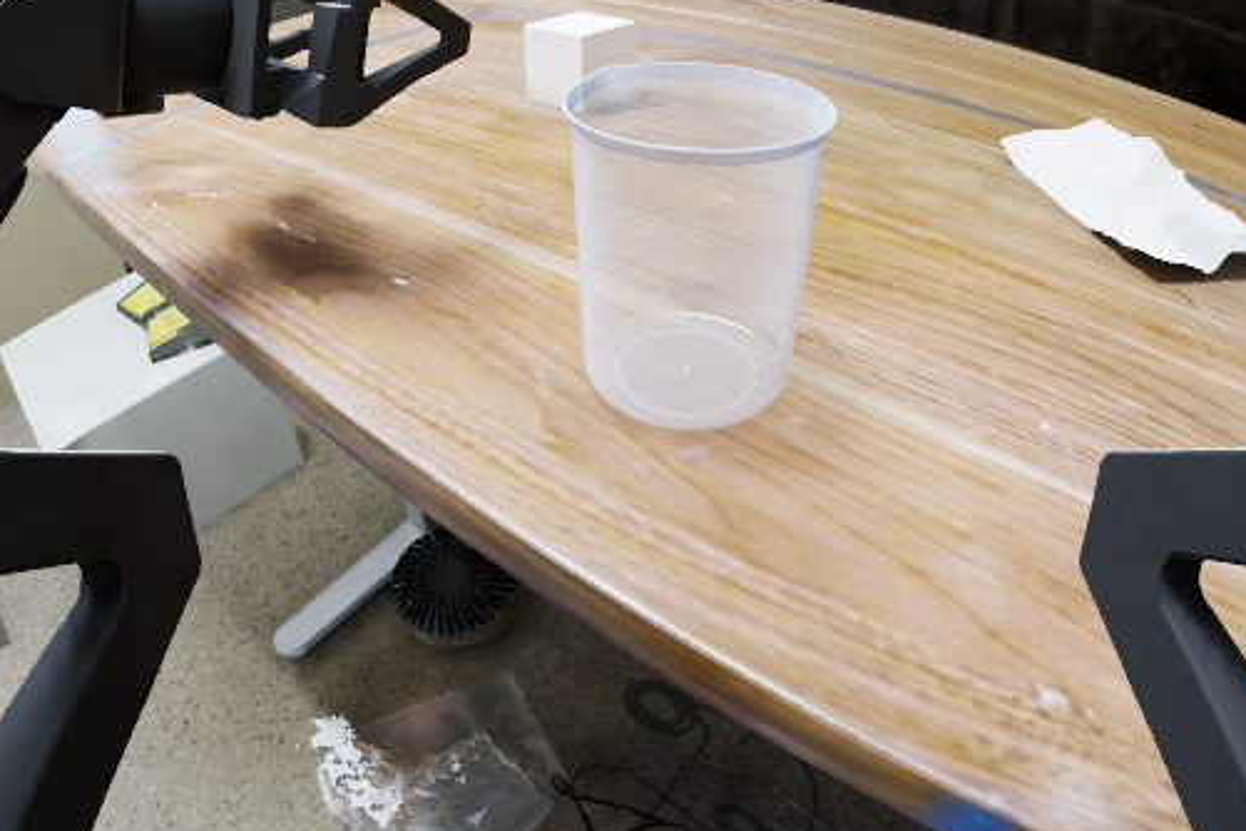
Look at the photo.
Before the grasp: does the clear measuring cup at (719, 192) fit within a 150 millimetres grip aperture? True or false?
True.
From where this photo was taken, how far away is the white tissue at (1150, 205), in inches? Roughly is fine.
14 inches.
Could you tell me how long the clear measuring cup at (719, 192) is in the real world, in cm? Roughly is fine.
12 centimetres.
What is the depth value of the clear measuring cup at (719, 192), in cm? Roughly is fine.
19 centimetres.
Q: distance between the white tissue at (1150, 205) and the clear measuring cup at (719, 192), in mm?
313 millimetres.
